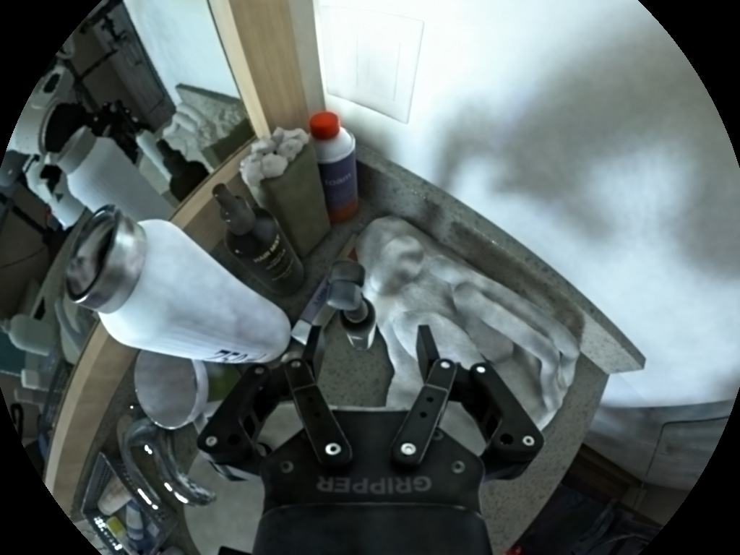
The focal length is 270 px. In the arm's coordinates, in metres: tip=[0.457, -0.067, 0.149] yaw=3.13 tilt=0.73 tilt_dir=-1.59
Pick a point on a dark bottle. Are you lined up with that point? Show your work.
Dark bottle: at (276, 269)
Where the gripper would land if lowered straight down: (369, 348)
Offset right in the image ≈ -0.094 m
Offset up in the image ≈ 0.070 m
Image right, in the arm's axes = (cos(yaw), sin(yaw)) = (cos(3.13), sin(3.13)) = (-1.000, 0.012)
Image up, in the arm's axes = (-sin(yaw), cos(yaw)) = (-0.012, -1.000)
Move = offset right × image right + offset up × image up = -0.094 × (-1.000, 0.012) + 0.070 × (-0.012, -1.000) = (0.093, -0.071) m
Target = tip + move = (0.457, -0.067) + (0.093, -0.071) = (0.550, -0.138) m
Length of the move = √(0.093² + (-0.071)²) = 0.117 m
Lined up (within 0.02 m)? 0.117 ≥ 0.02, so no
